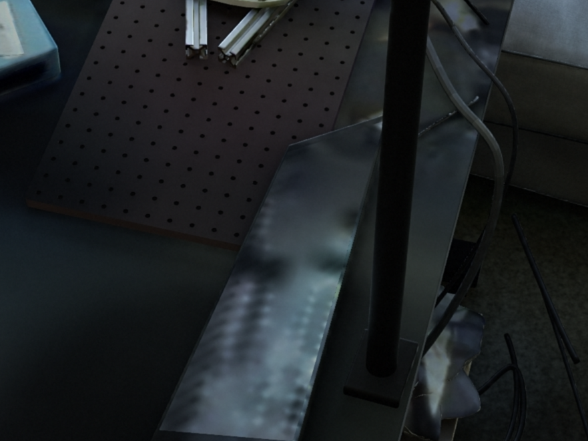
the spot at pixel <305, 238> camera distance ... 6.9 feet
the thick cable at <436, 331> camera distance ... 8.1 feet
depth to the long grey box at <241, 377> ... 6.5 feet
the spot at pixel <342, 303> camera distance ... 6.8 feet
depth reading for the thin black cable at <516, 133> ... 7.6 feet
extra depth of the spot at pixel <506, 415> over the spot at pixel <399, 268> ... 3.3 feet
the thick cable at <436, 331> → the thin black cable at <516, 133> length ... 1.0 feet
